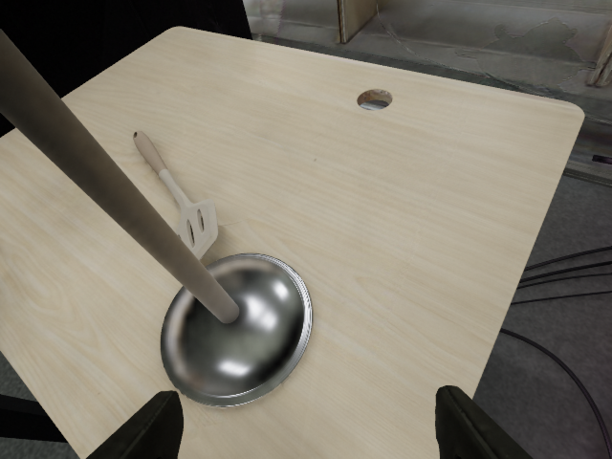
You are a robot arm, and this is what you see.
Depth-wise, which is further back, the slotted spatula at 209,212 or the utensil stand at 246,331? the slotted spatula
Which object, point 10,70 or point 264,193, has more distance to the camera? point 264,193
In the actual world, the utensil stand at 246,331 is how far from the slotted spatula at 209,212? around 0.129 m
